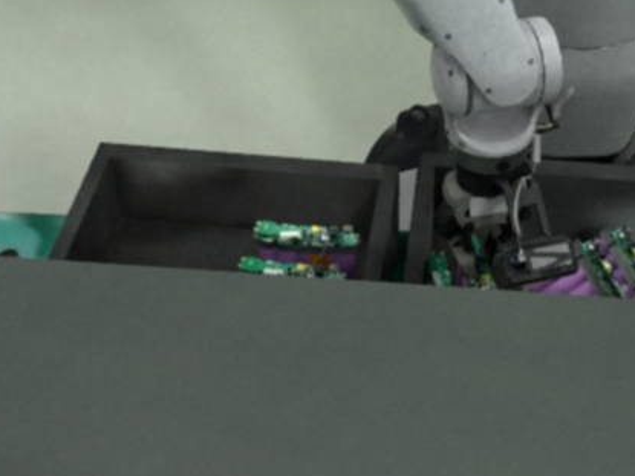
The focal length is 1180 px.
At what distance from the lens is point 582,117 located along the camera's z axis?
1.417 meters

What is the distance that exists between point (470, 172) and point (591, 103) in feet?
1.176

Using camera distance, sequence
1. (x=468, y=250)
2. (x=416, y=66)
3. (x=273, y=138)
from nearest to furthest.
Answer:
(x=468, y=250) < (x=273, y=138) < (x=416, y=66)

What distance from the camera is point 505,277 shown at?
1075 mm

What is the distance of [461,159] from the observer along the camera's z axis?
42.86 inches

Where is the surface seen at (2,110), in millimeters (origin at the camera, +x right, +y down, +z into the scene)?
(-756, -305, 2801)

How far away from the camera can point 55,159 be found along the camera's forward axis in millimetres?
2661

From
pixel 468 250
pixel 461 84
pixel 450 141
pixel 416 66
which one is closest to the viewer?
pixel 461 84

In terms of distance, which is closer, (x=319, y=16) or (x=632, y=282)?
(x=632, y=282)

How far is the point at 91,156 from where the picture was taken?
2664mm

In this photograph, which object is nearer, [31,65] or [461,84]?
[461,84]

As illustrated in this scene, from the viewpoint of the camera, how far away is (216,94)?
281.1cm

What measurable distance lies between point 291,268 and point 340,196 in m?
0.148

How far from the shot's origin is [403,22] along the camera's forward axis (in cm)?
299.2

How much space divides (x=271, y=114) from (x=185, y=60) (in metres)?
0.316

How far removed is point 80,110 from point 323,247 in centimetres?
163.6

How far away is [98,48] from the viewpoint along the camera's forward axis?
297.1 cm

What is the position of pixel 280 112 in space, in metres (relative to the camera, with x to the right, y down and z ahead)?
(-0.086, -0.293, 2.750)

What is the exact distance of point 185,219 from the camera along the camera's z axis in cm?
143.5

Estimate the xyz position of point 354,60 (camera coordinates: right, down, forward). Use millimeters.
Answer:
(90, -435, 2884)

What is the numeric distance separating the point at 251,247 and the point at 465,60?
1.631 ft

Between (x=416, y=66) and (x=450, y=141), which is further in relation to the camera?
(x=416, y=66)

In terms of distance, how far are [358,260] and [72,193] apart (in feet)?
4.375
